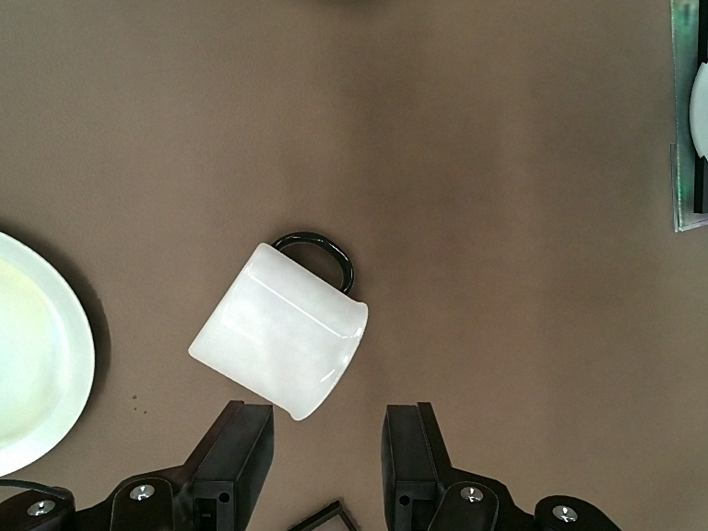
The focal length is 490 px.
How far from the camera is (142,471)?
0.385m

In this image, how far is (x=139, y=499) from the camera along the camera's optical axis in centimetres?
10.5

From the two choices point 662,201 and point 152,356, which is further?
point 662,201

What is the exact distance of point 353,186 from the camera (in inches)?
14.47

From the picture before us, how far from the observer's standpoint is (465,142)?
1.224ft

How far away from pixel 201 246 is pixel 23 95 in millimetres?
148

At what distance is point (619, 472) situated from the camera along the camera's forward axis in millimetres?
448

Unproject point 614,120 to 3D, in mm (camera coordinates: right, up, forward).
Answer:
(211, 117, 386)

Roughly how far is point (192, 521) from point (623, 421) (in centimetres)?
43.6

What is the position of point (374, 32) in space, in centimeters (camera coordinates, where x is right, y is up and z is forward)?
(1.5, 16.8, 35.0)

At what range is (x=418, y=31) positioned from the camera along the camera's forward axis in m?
0.354

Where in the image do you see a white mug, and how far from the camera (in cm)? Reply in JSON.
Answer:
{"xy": [272, 334], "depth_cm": 28.9}

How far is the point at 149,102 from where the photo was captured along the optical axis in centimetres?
33.9

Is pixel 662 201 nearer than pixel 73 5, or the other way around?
pixel 73 5

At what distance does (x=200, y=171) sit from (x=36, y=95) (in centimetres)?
11.2

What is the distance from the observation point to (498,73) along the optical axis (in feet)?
1.204

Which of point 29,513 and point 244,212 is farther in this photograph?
point 244,212

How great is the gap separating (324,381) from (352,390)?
0.349 feet
